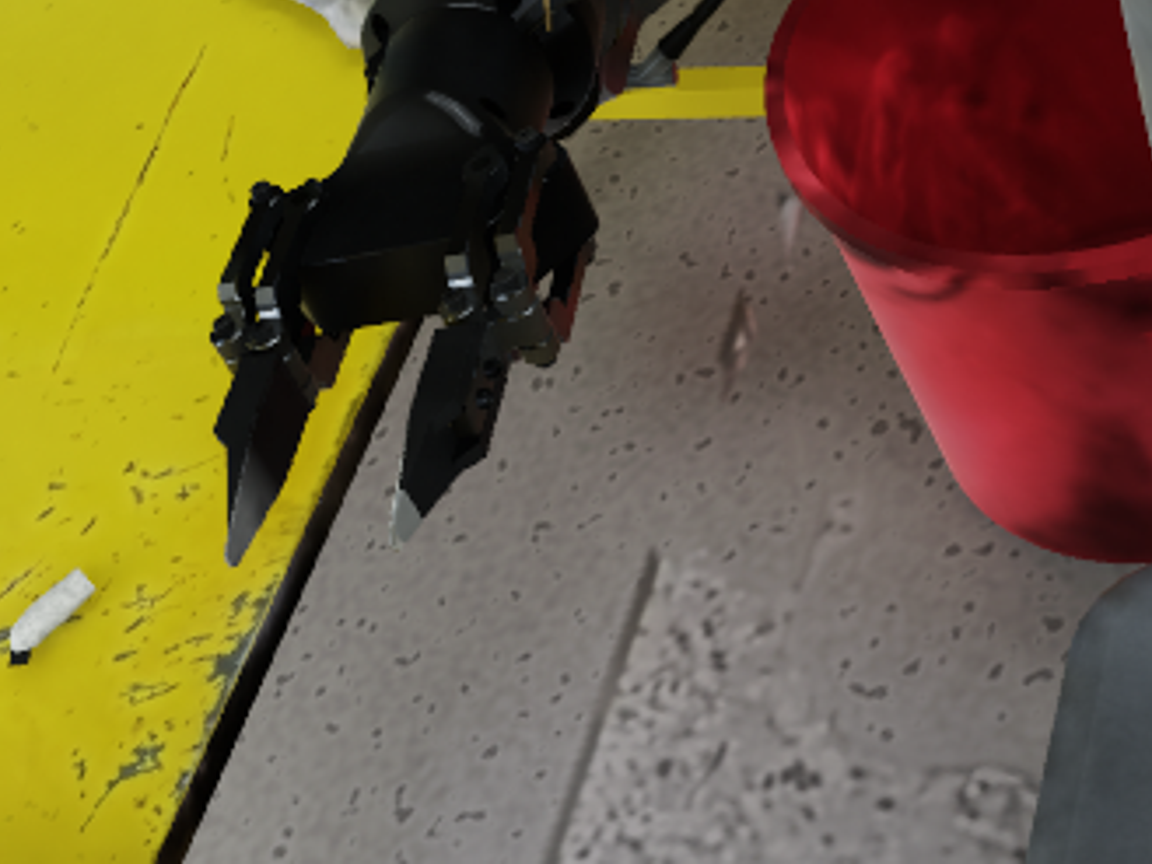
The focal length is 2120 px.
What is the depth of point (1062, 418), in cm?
111.3
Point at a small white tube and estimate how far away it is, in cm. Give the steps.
Position in the image: (57, 603)
Edge pixels: (10, 655), (83, 574)
Size in the image = √((83 − 10)² + (655 − 574)²) = 109 px
Physical size ≈ 3.8 cm
Depth = focal length × physical size ÷ size in the image = 2120 × 3.8 ÷ 109 = 73.9 cm
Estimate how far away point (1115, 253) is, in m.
0.993
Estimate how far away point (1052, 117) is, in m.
1.307
